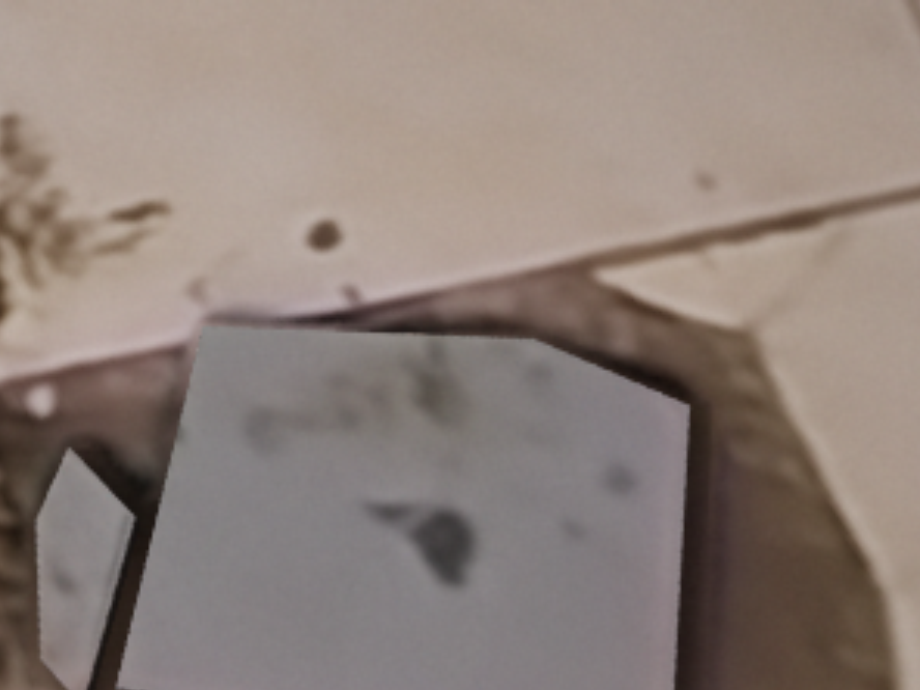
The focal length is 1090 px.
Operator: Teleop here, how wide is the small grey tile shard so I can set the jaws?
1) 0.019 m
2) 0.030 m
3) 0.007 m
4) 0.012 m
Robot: 2
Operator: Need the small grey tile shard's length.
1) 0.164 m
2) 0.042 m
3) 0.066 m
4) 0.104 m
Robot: 3
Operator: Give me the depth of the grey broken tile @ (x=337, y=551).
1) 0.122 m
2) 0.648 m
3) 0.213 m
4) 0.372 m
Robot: 4
